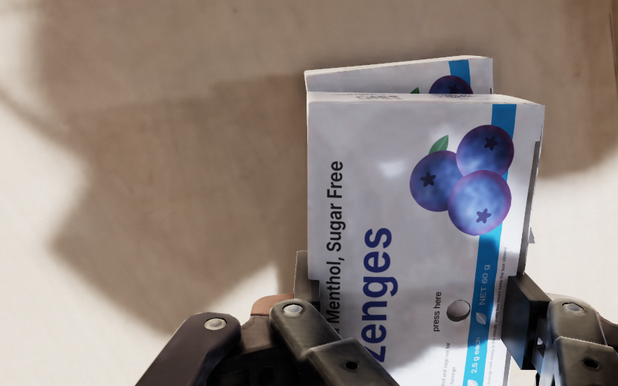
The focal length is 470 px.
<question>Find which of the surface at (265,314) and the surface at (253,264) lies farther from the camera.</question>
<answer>the surface at (253,264)</answer>
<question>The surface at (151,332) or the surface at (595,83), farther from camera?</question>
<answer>the surface at (151,332)</answer>
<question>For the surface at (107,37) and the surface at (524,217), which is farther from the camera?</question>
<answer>the surface at (107,37)</answer>
